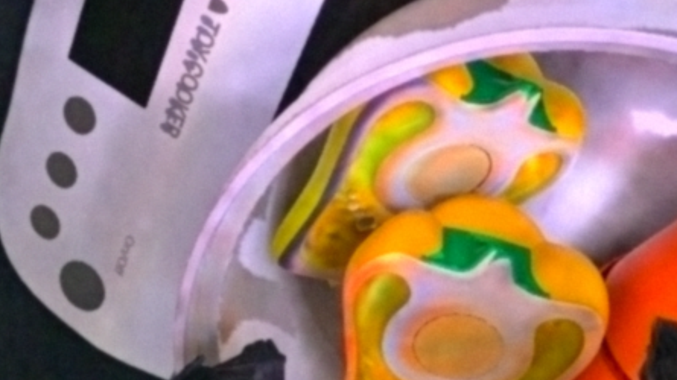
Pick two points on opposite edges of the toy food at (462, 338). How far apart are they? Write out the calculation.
Actual span ≈ 4.4 cm
Endpoints: (343, 327), (597, 351)
Span in pixels = √((597 - 343)² + (351 - 327)²) = 255 px
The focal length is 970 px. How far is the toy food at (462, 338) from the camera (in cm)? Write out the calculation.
Distance from the camera = focal length × actual span / span in pixels = 970 × 4.4 / 255 = 16.7 cm
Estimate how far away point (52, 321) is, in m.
0.270
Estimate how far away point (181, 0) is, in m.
0.186
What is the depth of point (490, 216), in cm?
16.7
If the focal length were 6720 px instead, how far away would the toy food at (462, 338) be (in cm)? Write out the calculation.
Distance from the camera = focal length × actual span / span in pixels = 6720 × 4.4 / 255 = 116.0 cm
